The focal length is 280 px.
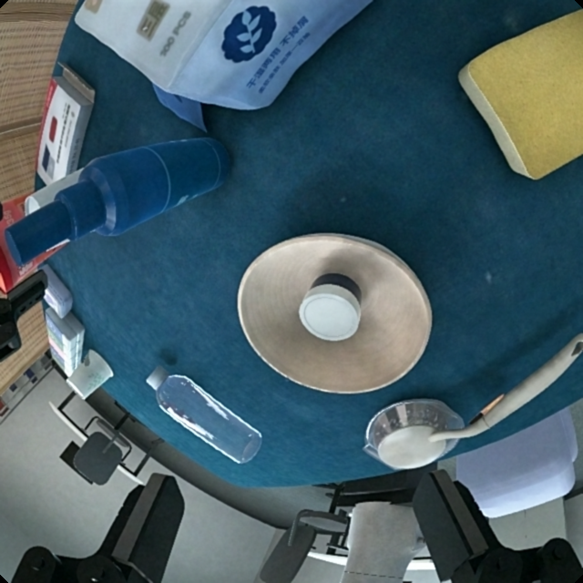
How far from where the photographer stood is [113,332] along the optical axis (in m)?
0.383

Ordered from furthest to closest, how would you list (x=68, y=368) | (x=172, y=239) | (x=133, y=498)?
(x=68, y=368), (x=172, y=239), (x=133, y=498)

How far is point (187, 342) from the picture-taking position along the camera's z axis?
1.031ft

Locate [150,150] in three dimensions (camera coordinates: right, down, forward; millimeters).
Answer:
(-74, -74, 121)

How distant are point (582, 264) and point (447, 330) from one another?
12.6 centimetres

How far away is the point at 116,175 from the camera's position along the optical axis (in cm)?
10.1

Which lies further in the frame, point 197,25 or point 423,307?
point 423,307

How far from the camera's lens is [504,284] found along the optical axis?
0.527 ft

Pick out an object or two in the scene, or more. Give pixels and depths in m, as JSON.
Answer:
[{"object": "beige bowl", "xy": [388, 346], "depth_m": 0.186}, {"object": "small blue bottle", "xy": [169, 178], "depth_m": 0.129}, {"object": "clear plastic bottle", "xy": [217, 432], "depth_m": 0.327}]

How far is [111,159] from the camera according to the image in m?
0.102

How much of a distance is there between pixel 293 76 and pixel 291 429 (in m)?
0.382

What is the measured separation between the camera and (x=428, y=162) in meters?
0.141

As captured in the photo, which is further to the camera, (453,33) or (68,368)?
(68,368)

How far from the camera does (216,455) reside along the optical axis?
0.526 metres

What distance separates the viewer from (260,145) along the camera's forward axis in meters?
0.169

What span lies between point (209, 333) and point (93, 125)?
25.6 cm

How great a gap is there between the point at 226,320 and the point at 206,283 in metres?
0.042

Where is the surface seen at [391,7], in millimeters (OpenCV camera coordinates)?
(58, -164, 94)
